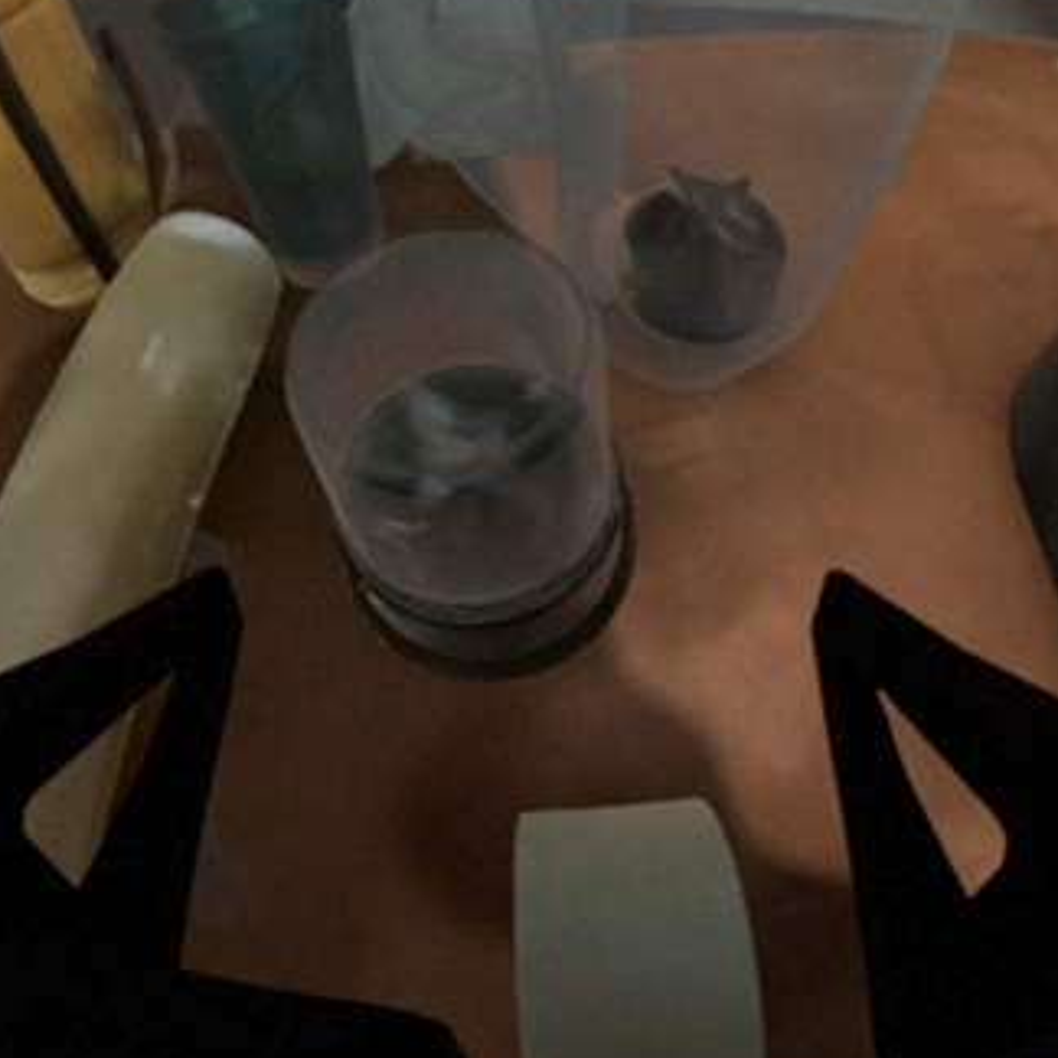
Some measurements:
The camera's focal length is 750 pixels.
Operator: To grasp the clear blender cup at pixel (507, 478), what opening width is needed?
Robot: Around 0.064 m
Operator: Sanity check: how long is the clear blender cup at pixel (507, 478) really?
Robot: Around 0.102 m
